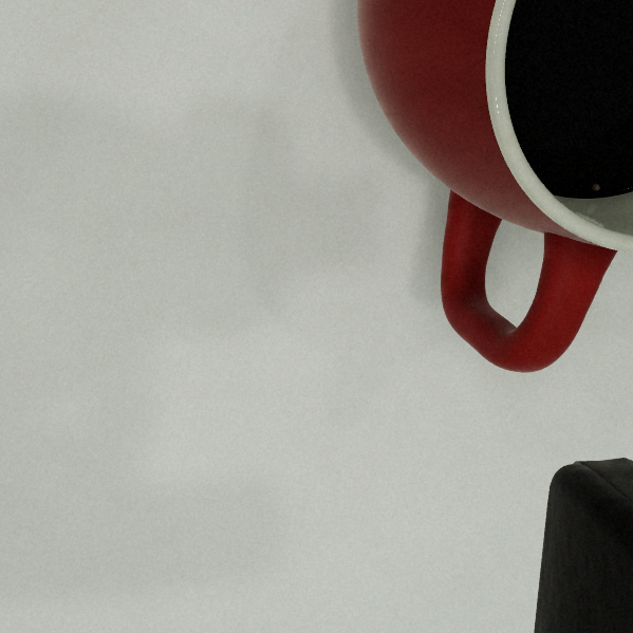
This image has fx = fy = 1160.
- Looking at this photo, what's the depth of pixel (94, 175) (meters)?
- ~0.276 m
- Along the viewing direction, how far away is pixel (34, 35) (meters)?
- ~0.261 m
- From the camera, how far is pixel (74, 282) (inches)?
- ~11.2 in
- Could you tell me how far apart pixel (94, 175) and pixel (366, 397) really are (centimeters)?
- ~9.6 cm
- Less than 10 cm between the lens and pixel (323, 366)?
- No
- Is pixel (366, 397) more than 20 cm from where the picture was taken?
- Yes
